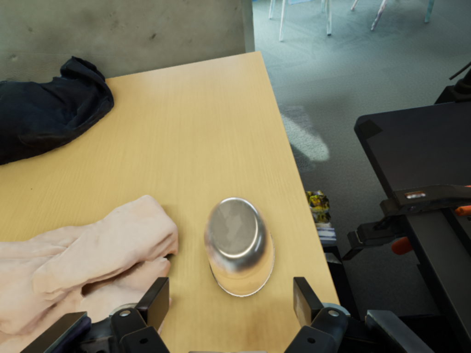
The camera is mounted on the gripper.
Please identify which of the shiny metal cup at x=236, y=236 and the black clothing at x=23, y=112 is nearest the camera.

the shiny metal cup

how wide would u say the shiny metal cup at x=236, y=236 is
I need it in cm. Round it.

6 cm

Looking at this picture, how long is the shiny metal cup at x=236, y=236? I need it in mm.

99 mm

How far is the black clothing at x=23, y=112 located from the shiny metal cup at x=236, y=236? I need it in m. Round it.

0.40 m

